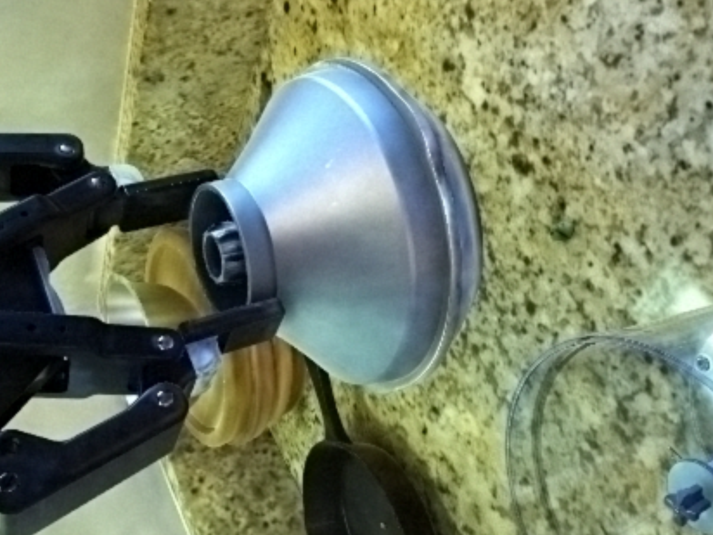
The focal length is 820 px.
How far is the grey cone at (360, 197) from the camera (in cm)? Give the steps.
True size ~ 10.3 cm
Endpoints: (285, 340), (414, 97)
Apparent size = sqrt((414 - 285)**2 + (340 - 97)**2) = 275 px
Distance from the camera = focal length * true size / apparent size = 820 * 10.3 / 275 = 30.7 cm
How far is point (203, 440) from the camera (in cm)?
71.0
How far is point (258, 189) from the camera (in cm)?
29.3
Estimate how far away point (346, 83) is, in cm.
30.2
